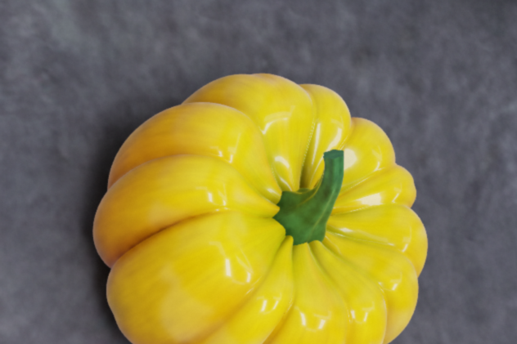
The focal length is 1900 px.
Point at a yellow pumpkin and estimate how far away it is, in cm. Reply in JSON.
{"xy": [262, 255], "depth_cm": 43.5}
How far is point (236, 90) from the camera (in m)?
0.45
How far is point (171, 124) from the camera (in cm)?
44.1
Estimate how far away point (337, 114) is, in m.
0.46
